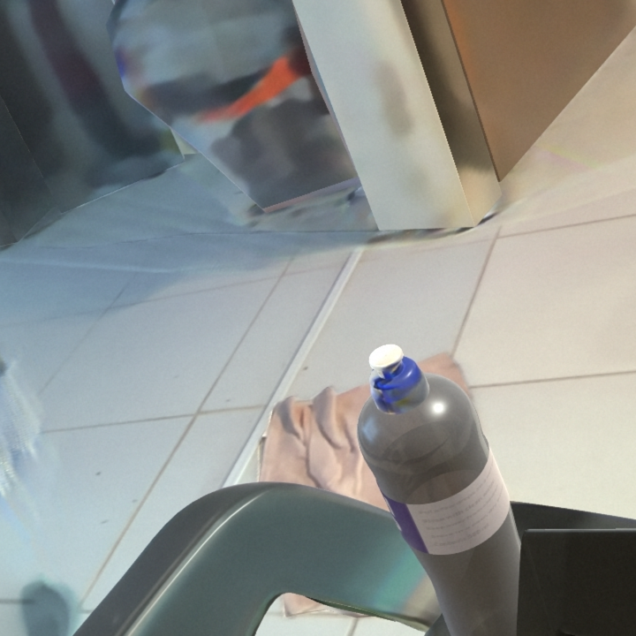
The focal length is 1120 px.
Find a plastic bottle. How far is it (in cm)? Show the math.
Position in the image: (482, 543)
Endpoints: (400, 533), (506, 489)
Apparent span = sqrt((506 - 400)^2 + (533 - 489)^2) = 115 px
Physical span ≈ 5.6 cm
Distance from the camera = focal length * physical span / apparent span = 1120 * 5.6 / 115 = 54.5 cm
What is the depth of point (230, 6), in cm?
201.0
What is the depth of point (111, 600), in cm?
59.9
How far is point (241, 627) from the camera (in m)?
0.613
